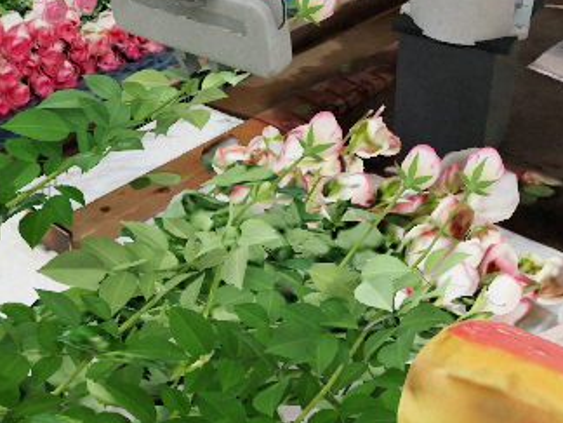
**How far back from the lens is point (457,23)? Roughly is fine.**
50 inches

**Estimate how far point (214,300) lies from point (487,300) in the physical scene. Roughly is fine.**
11 inches

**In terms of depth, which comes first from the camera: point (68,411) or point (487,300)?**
Point (68,411)

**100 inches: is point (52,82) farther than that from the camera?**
No

